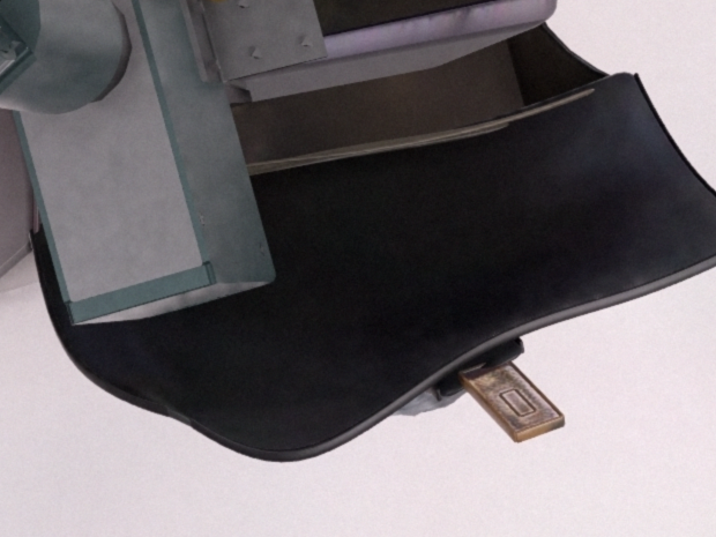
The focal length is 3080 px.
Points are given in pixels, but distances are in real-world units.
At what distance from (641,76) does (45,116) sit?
47.0cm

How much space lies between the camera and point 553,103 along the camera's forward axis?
111.7cm

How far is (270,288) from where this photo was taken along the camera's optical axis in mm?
1066

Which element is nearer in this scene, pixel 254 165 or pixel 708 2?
pixel 254 165

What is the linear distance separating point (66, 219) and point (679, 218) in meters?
0.287

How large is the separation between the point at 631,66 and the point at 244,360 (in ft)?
1.033

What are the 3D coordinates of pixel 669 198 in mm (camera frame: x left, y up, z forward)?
(-111, 25, 1091)

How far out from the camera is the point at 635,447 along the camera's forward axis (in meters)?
1.266

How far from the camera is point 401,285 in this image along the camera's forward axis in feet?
3.546

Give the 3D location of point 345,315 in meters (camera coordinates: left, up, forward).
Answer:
(0.004, -0.016, 1.065)

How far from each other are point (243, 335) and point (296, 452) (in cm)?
5.9

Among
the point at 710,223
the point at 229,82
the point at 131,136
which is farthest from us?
the point at 710,223

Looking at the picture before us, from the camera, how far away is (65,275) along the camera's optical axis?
867mm

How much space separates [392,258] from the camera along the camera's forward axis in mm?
1088

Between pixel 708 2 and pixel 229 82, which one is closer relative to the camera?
pixel 229 82

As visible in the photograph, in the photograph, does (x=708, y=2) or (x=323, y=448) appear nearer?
(x=323, y=448)

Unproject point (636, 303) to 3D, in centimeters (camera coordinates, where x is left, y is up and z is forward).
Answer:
(-11.6, -1.4, 127.4)

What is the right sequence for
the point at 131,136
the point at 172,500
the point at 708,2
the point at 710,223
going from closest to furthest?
the point at 131,136 < the point at 710,223 < the point at 172,500 < the point at 708,2

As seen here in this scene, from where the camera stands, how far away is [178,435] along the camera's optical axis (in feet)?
4.007

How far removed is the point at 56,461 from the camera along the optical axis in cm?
120.9

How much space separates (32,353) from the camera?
3.976ft

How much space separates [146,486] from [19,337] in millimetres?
77

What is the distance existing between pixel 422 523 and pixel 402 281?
187mm
